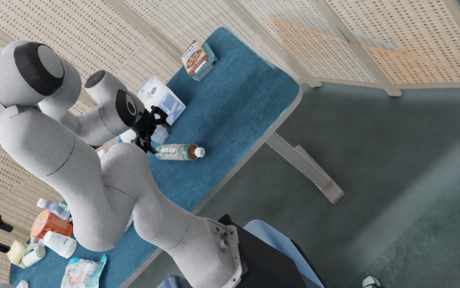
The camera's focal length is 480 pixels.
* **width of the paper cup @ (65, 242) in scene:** 0.06 m
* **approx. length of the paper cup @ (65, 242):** 0.10 m
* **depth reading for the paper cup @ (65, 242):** 1.77 m
